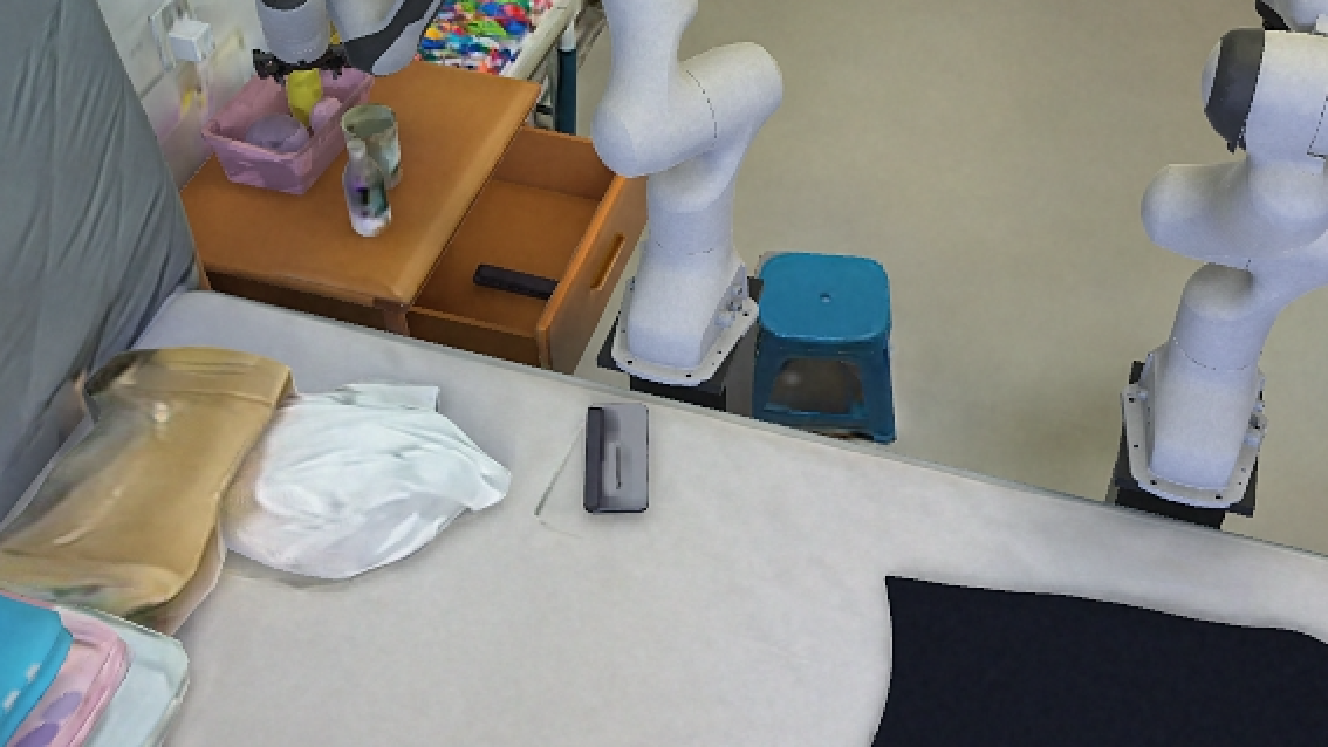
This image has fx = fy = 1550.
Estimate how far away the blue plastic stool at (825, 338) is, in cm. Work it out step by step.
Real size ≈ 28.5 cm
Edge pixels: (824, 426), (827, 255)
Size in the image = sqrt((827 - 824)^2 + (426 - 255)^2) = 171 px
Depth = focal length * real size / size in the image = 1550 * 28.5 / 171 = 258.3 cm
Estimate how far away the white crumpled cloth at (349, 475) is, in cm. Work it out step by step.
Real size ≈ 28.0 cm
Edge pixels: (231, 550), (444, 416)
Size in the image = sqrt((444 - 231)^2 + (550 - 416)^2) = 252 px
Depth = focal length * real size / size in the image = 1550 * 28.0 / 252 = 172.2 cm
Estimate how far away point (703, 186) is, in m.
1.93
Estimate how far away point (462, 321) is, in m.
2.19
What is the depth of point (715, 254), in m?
2.00
